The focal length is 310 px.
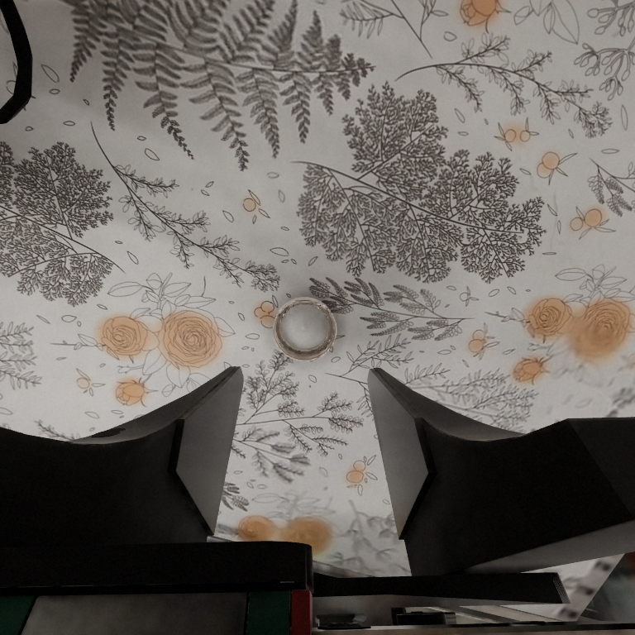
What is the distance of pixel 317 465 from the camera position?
9.01 inches

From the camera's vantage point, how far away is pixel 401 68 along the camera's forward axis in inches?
6.66

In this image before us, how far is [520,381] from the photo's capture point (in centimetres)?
22.2

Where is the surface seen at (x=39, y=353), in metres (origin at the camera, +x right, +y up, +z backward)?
(-0.178, -0.023, -0.196)

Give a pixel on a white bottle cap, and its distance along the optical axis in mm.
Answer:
(308,328), 201 mm

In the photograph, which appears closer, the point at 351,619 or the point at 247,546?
the point at 247,546

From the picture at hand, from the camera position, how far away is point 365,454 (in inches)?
9.02

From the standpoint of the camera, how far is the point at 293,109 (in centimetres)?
17.1

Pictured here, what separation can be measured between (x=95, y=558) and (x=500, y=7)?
10.32 inches

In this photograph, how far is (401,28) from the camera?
165mm

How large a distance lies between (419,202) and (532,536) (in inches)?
7.01

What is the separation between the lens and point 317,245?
0.623ft

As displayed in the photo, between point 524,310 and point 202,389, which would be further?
point 524,310

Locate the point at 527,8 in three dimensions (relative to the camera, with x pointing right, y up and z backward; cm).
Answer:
(11.4, 16.7, -16.6)

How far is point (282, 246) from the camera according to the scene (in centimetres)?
18.9

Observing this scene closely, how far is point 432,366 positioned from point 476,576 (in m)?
0.157

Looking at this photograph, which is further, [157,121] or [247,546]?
[157,121]
